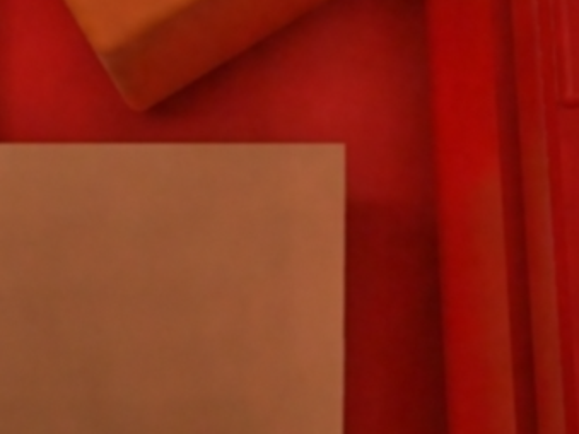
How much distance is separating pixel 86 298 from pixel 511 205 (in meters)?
0.051

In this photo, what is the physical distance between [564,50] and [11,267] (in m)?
0.070

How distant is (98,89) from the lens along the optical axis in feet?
0.688

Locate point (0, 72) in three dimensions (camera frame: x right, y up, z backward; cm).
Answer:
(-4.0, 2.0, -21.1)

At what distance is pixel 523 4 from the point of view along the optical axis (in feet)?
0.486

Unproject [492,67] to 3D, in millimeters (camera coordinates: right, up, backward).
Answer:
(20, 15, -154)

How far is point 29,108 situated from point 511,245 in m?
0.084

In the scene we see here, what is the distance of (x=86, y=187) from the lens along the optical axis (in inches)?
6.88

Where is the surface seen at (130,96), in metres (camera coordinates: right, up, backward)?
(-0.021, 0.016, -0.200)

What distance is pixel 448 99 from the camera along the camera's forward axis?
0.189 meters

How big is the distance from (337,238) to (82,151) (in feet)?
0.101

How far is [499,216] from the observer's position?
15.3 centimetres

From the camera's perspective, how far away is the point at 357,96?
0.683ft

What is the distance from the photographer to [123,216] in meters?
0.174

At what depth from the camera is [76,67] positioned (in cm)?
21.0

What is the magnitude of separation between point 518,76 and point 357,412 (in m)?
0.065

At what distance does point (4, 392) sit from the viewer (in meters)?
0.174
